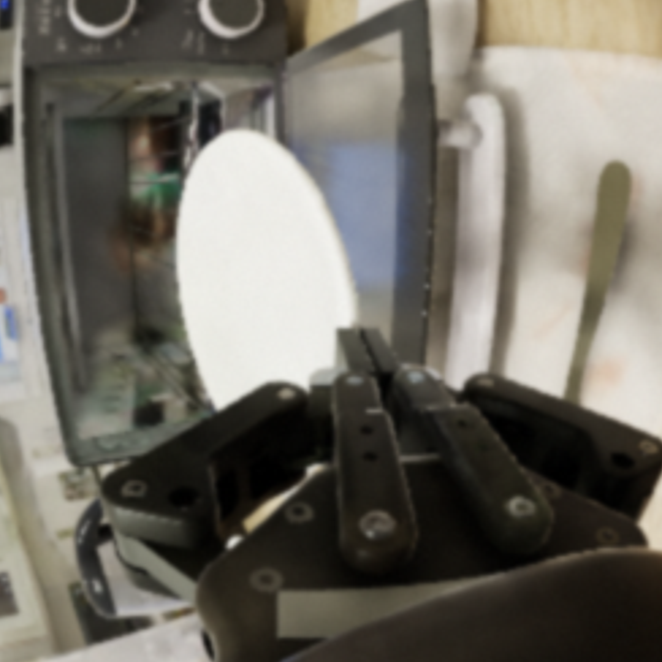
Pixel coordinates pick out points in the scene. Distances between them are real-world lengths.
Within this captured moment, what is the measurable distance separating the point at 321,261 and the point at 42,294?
0.654 feet

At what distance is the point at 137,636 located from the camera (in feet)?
4.415

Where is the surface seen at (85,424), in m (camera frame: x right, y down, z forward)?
(-0.190, 0.077, 0.338)

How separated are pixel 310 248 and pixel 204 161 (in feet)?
0.279

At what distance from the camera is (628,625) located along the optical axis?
0.032 m

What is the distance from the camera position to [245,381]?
27.8 cm

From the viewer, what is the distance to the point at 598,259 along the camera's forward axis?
186mm

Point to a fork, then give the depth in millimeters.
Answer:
[609, 188], 177 millimeters

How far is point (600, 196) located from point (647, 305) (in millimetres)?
50

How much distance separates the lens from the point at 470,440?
0.307 ft

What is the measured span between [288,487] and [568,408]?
75 millimetres

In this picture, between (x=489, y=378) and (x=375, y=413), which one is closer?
(x=375, y=413)

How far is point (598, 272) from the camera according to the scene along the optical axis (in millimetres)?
186

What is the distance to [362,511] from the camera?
75 millimetres

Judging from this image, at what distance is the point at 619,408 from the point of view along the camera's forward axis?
195 millimetres

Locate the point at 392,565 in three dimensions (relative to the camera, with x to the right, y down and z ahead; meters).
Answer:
(0.010, 0.036, 0.068)

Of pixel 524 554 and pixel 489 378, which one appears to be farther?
pixel 489 378

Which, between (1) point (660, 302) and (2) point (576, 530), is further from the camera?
(1) point (660, 302)
